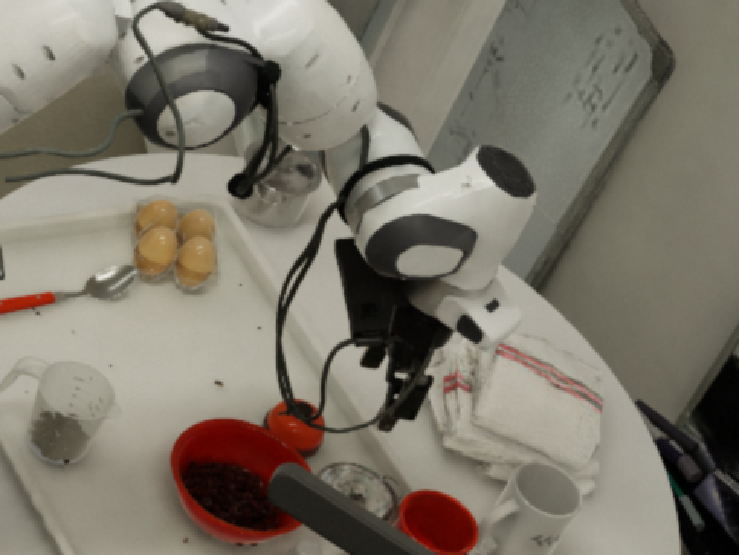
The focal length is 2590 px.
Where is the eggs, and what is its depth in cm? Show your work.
Location: (159, 248)
Edges: (131, 243), (219, 240)
Apparent span = √((219 - 131)² + (243 - 240)²) = 88 px
Actual span ≈ 10.1 cm
Depth = focal length · actual span / apparent span = 2590 · 10.1 / 88 = 297.3 cm
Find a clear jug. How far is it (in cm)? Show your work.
Location: (55, 381)
Edges: (18, 362), (94, 438)
Apparent span = √((94 - 18)² + (438 - 362)²) = 107 px
Actual span ≈ 11.4 cm
Depth = focal length · actual span / apparent span = 2590 · 11.4 / 107 = 275.9 cm
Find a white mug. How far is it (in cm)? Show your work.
Location: (519, 517)
Edges: (499, 497), (560, 538)
Apparent span = √((560 - 499)² + (538 - 497)²) = 73 px
Actual span ≈ 8.0 cm
Depth = focal length · actual span / apparent span = 2590 · 8.0 / 73 = 283.8 cm
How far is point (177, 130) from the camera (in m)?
2.089
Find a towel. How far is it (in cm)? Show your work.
Location: (512, 384)
Edges: (474, 366), (600, 423)
Apparent span = √((600 - 474)² + (423 - 366)²) = 138 px
Actual span ≈ 15.9 cm
Depth = focal length · actual span / apparent span = 2590 · 15.9 / 138 = 298.4 cm
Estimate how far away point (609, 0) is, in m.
3.488
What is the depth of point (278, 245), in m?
3.123
